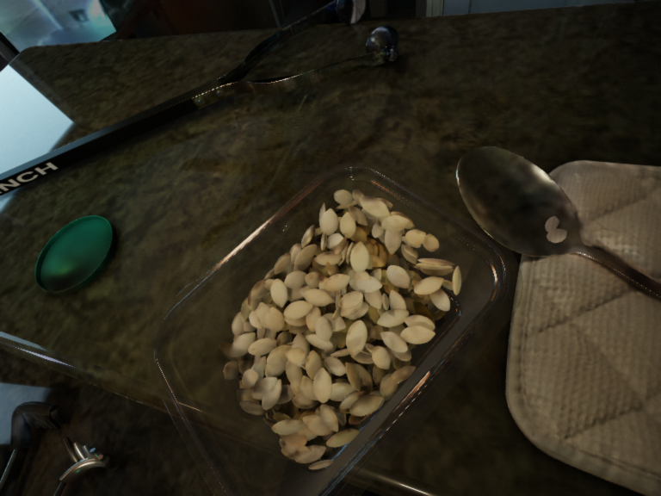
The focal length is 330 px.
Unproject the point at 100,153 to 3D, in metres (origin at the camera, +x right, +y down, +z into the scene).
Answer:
(-0.286, -0.117, 0.411)

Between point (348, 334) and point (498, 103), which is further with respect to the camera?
point (498, 103)

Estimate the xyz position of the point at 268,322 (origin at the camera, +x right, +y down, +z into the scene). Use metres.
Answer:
(-0.040, 0.047, 0.210)

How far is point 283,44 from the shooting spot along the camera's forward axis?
437 millimetres

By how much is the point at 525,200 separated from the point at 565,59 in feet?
0.596

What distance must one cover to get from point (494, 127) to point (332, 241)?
0.637 ft

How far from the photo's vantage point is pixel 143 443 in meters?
0.402

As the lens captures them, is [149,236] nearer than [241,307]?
No

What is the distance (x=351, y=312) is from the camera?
203mm

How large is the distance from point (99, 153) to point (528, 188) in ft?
1.540

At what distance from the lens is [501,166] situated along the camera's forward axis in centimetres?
24.2

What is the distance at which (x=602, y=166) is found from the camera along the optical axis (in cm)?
24.4

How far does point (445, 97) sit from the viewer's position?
12.87 inches

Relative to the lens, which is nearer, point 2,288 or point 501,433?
point 501,433

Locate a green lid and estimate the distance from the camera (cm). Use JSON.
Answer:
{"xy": [88, 241], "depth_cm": 33.8}

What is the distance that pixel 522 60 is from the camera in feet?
1.076

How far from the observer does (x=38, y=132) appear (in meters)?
0.469

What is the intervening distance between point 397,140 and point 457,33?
168 millimetres
